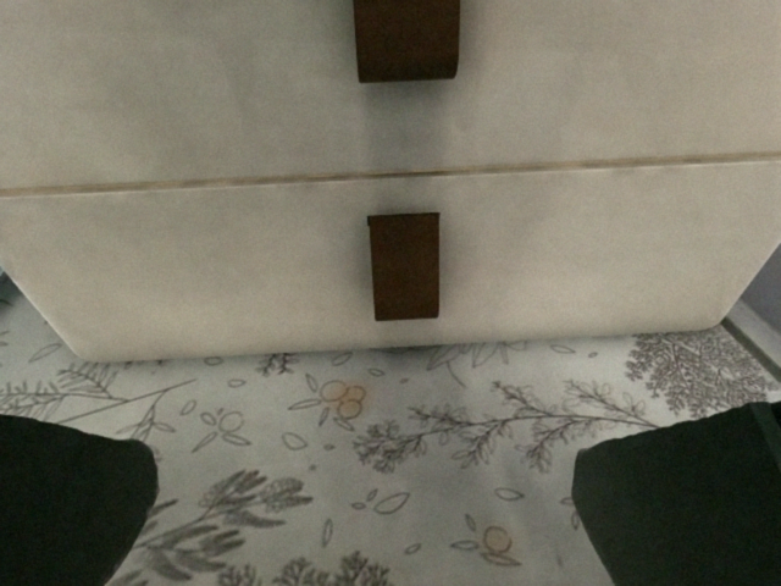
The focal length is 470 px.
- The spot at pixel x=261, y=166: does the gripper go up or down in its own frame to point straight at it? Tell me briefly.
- Move the gripper up.
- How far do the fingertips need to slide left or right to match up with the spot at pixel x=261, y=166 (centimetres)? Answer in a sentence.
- The off-center distance of the spot at pixel x=261, y=166 from the gripper centerline is 3 cm left.
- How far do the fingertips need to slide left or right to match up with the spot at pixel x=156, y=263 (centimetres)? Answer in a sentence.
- The off-center distance of the spot at pixel x=156, y=263 from the gripper centerline is 7 cm left.
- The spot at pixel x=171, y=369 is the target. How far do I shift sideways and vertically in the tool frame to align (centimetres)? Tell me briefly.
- Go 8 cm left and 3 cm down.
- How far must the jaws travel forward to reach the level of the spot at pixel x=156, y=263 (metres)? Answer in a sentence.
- Ignoring sideways offset, the spot at pixel x=156, y=263 is ahead of the fingertips along the gripper's axis by 0.06 m.
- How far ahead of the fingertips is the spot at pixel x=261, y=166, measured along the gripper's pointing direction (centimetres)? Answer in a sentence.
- Counting only the direction the gripper points, the spot at pixel x=261, y=166 is ahead of the jaw tips by 5 cm.
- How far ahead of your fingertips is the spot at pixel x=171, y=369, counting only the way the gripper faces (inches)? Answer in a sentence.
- For the fingertips to be even with the spot at pixel x=171, y=369, the arm must advance 3 in.
